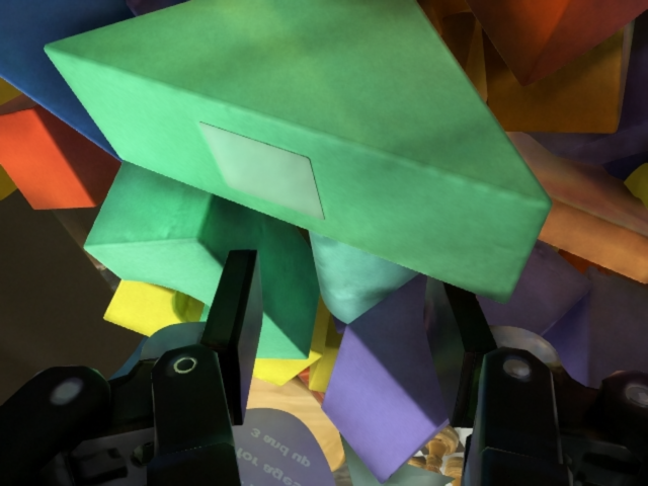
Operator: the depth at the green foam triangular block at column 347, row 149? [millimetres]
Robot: 89
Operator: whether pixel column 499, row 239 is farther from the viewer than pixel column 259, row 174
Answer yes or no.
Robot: no
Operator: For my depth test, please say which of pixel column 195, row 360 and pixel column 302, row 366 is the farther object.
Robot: pixel column 302, row 366
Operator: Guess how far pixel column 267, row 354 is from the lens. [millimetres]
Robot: 185
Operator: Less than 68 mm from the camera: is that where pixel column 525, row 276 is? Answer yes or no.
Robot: no
